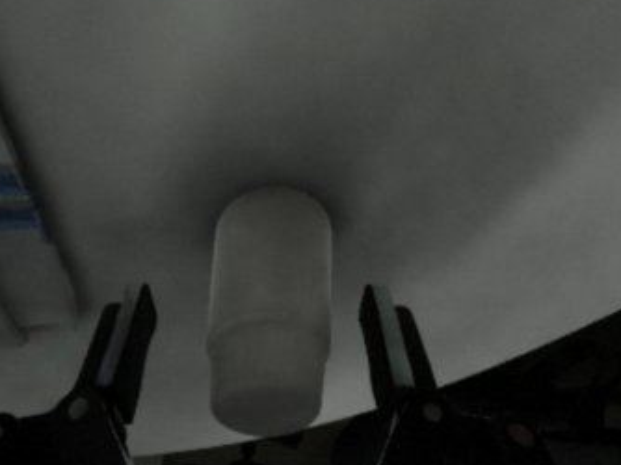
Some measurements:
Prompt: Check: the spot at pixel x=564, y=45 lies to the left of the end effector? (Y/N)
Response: N.

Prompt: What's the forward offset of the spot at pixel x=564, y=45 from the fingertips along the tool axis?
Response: 16 mm.

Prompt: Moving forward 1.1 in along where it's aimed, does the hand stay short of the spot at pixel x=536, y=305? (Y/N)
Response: N.

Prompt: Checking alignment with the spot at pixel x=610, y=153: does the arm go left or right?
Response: Right.

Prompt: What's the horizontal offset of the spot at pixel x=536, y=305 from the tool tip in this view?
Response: Right by 122 mm.

